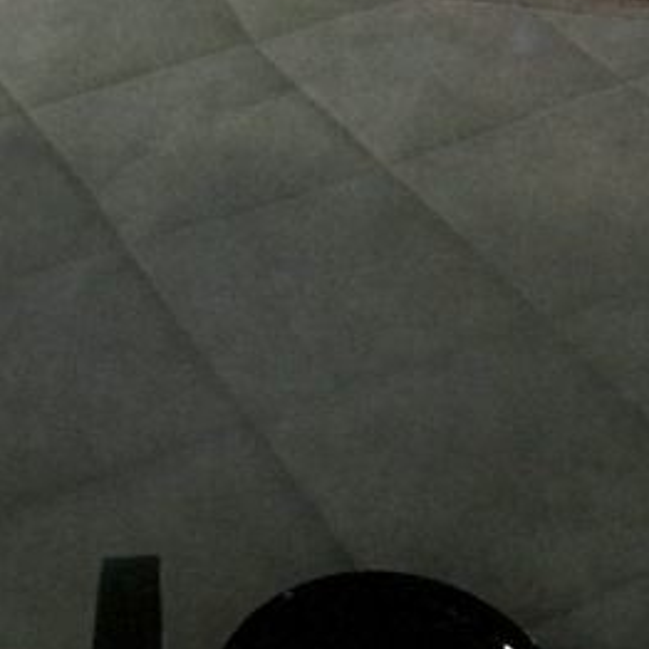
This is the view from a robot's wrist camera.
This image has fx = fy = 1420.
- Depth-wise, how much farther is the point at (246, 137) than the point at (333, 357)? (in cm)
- It's 4.5 cm farther away.
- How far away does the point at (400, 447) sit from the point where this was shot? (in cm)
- I'd estimate 22.2 cm.
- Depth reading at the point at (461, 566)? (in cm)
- About 20.6 cm.
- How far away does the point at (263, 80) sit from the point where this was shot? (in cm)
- Estimated at 29.6 cm.
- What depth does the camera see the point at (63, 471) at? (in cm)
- The depth is 21.6 cm.
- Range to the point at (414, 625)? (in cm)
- Around 19.3 cm.
